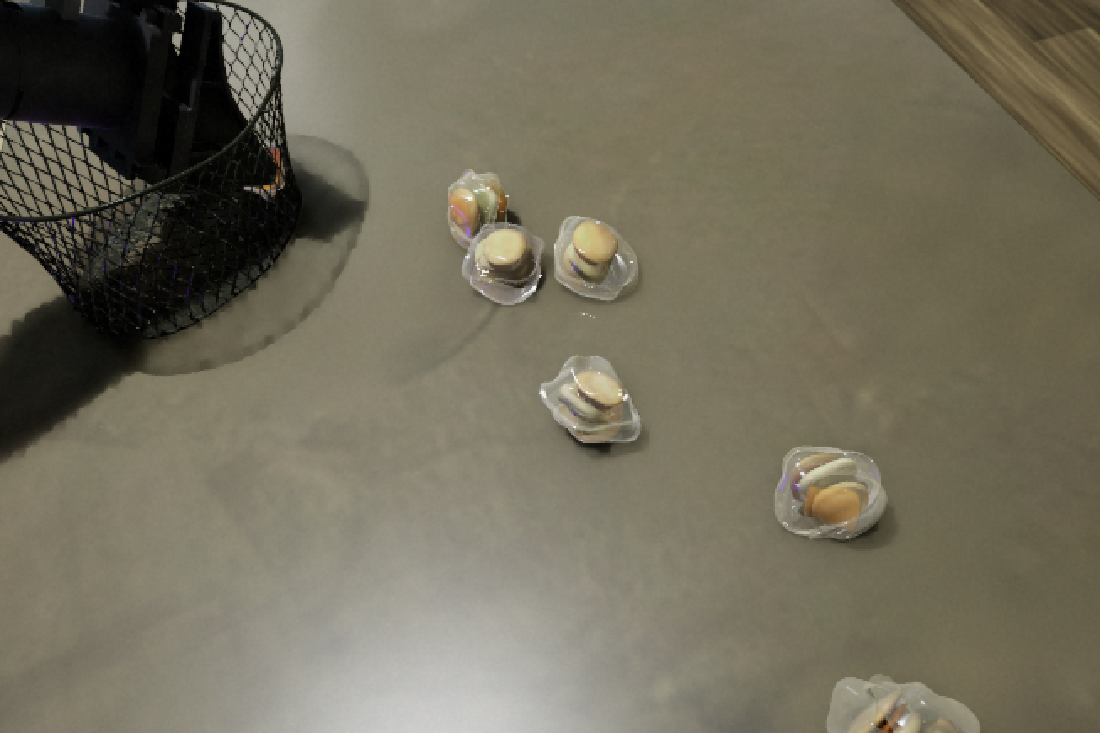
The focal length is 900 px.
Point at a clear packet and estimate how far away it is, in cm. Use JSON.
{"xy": [614, 413], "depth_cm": 41.2}
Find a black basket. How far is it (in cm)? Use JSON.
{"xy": [221, 294], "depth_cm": 52.9}
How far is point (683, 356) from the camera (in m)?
0.459
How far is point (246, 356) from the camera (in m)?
0.501
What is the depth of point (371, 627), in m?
0.392
